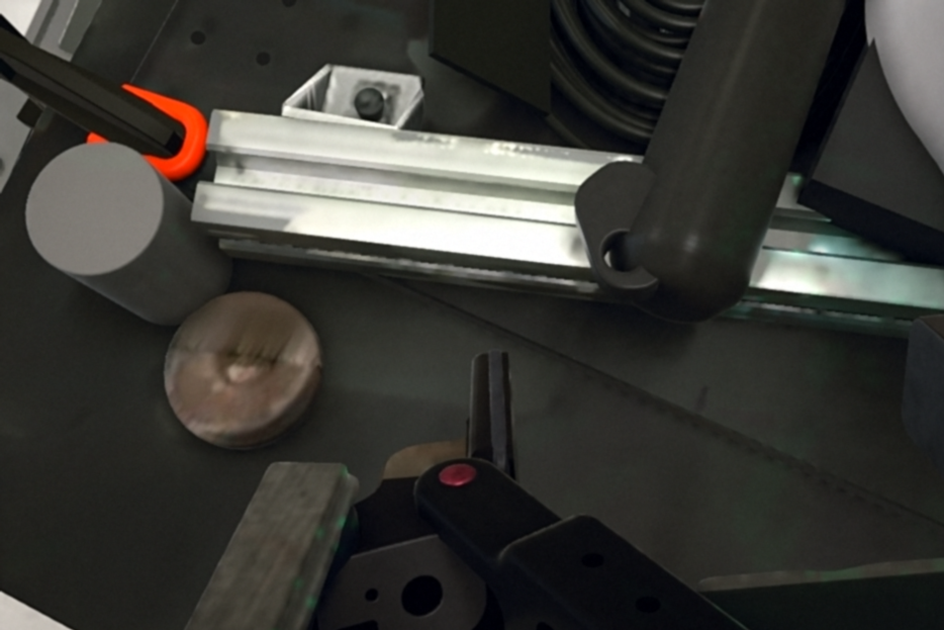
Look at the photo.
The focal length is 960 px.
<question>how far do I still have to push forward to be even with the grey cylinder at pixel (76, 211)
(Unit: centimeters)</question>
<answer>Projected onto the approach axis, the distance from the fingertips to the grey cylinder at pixel (76, 211) comes to 13.9 cm.</answer>
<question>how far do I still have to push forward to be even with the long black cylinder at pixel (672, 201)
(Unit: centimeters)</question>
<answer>Projected onto the approach axis, the distance from the fingertips to the long black cylinder at pixel (672, 201) comes to 9.1 cm.</answer>
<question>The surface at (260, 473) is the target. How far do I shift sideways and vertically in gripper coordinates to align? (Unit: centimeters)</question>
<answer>The in-plane displacement from the gripper axis to the surface at (260, 473) amounts to 12.2 cm left and 10.7 cm down.</answer>
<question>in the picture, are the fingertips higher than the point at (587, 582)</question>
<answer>Yes.</answer>
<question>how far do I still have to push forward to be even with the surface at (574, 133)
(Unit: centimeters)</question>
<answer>Projected onto the approach axis, the distance from the fingertips to the surface at (574, 133) comes to 19.0 cm.</answer>
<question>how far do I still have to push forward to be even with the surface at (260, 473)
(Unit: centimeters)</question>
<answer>Projected onto the approach axis, the distance from the fingertips to the surface at (260, 473) comes to 14.2 cm.</answer>
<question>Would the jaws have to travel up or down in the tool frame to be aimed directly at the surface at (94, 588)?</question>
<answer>For pointing at the surface at (94, 588), the required vertical shift in the gripper frame is down.</answer>
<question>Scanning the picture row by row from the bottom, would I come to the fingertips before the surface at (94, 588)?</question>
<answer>No.</answer>
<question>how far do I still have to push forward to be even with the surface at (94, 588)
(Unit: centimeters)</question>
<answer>Projected onto the approach axis, the distance from the fingertips to the surface at (94, 588) comes to 12.2 cm.</answer>
